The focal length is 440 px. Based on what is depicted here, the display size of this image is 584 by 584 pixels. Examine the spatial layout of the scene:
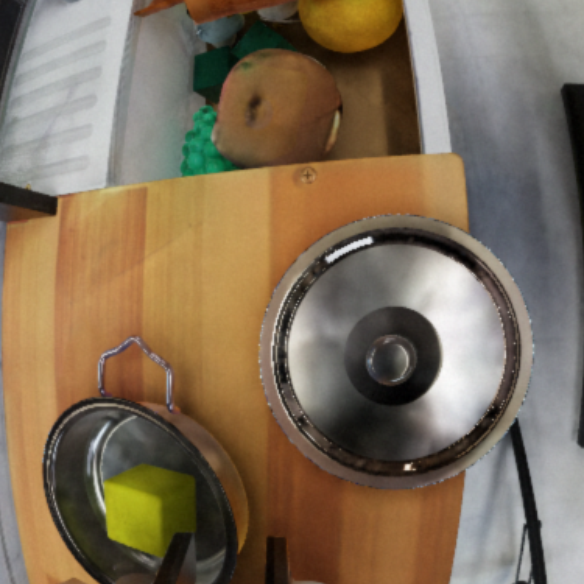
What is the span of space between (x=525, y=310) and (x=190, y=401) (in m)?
0.136

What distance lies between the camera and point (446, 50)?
693 millimetres

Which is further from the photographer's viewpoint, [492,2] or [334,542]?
[492,2]

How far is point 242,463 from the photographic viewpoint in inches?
6.79

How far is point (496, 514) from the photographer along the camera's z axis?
2.122 ft

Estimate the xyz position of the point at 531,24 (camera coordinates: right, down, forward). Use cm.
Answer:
(46.8, -49.4, 64.0)

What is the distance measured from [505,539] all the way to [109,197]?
80.9cm

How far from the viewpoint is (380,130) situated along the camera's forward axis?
0.248 m

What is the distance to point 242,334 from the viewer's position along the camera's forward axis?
0.571 feet

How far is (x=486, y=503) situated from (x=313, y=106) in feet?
2.364

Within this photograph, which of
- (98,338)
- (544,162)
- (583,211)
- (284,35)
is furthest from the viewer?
(544,162)

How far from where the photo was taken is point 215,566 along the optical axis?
17.1cm

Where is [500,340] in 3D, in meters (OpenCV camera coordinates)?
(0.073, 0.018, 0.143)

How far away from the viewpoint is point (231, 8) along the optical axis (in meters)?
0.187

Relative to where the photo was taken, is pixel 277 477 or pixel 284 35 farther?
pixel 284 35

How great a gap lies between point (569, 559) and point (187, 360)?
83.7 cm

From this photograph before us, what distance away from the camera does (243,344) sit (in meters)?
0.174
